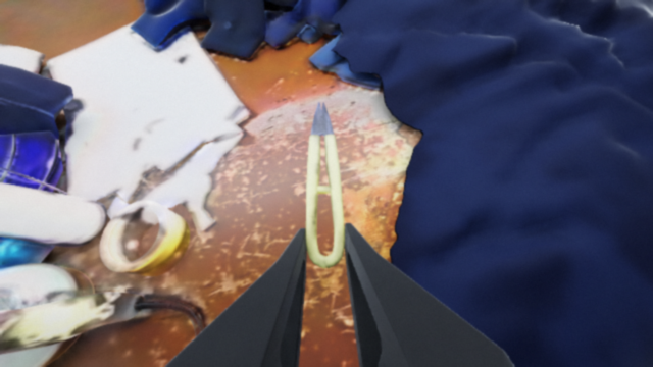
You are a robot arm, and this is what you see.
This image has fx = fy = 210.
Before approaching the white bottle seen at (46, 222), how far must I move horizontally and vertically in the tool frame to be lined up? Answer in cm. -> It's 30.6 cm to the left and 7.3 cm down in the gripper's frame.
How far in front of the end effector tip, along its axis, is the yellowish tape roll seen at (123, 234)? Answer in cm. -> Around 10.7 cm forward.
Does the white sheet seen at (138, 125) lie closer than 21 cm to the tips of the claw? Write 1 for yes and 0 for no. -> 0
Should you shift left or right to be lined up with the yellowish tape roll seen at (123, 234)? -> Looks like left.
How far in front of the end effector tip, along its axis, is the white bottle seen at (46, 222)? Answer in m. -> Around 0.101 m forward.
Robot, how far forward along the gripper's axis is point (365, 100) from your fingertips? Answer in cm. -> 24.7 cm.
